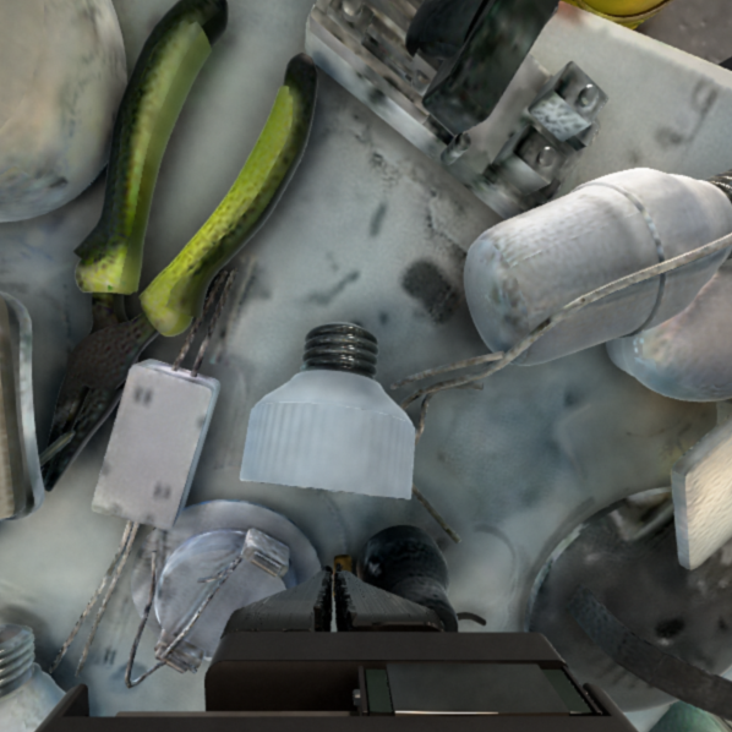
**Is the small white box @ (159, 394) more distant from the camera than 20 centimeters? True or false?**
false

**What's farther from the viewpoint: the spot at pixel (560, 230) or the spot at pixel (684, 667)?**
spot at pixel (684, 667)

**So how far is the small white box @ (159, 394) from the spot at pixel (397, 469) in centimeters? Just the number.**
8.3

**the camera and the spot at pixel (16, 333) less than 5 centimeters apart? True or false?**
false

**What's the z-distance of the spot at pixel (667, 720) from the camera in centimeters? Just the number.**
20.7

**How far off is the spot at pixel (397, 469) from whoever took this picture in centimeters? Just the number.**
10.6

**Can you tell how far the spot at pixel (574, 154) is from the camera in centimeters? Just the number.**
14.1

